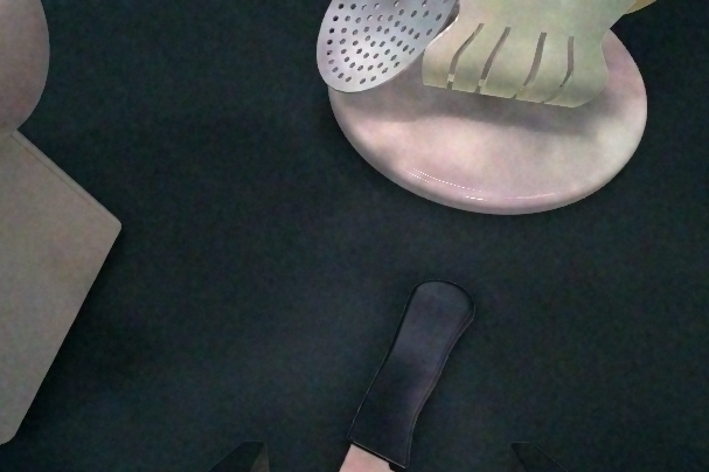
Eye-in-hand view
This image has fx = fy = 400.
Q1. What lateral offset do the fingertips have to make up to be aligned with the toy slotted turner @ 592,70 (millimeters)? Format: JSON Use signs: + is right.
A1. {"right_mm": 58}

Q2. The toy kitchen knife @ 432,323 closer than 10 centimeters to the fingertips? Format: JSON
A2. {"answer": true}

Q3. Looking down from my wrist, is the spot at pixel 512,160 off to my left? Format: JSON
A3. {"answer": false}

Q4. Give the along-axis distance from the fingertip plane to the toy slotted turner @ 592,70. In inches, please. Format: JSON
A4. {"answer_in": 2.3}

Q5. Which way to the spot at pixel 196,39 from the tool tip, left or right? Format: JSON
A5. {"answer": "left"}

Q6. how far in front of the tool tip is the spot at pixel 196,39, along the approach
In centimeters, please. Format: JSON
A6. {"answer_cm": 14.1}

